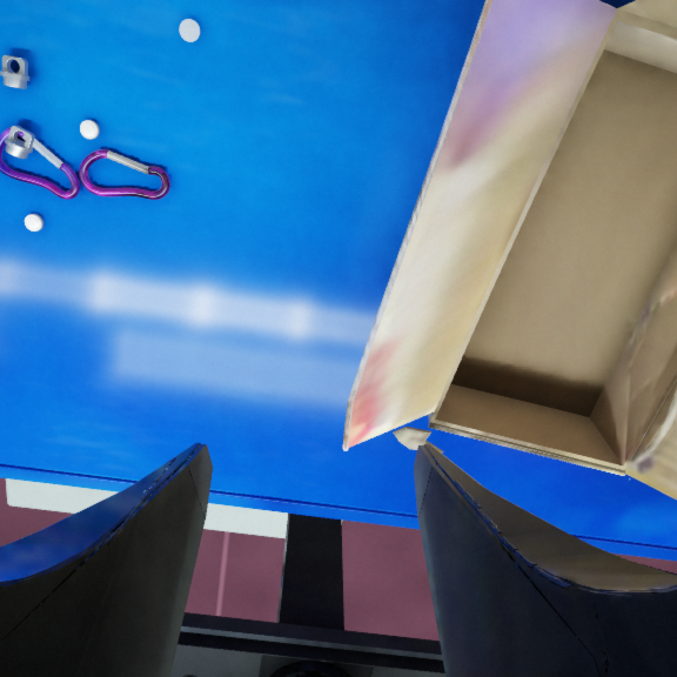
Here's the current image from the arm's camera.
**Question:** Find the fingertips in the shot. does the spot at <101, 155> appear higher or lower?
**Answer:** Higher

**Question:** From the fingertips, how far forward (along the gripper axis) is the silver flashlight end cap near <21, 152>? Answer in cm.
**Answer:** 18.7 cm

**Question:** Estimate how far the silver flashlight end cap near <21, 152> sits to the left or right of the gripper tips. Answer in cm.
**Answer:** 15.3 cm to the left

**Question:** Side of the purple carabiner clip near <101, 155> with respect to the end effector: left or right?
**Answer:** Left

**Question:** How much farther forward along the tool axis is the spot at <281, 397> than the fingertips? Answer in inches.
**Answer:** 5.5 in

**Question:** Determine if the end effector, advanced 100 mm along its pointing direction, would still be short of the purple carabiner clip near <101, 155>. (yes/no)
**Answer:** Yes

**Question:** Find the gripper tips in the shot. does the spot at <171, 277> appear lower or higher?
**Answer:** Higher

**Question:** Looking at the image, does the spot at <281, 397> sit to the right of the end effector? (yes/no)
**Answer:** No

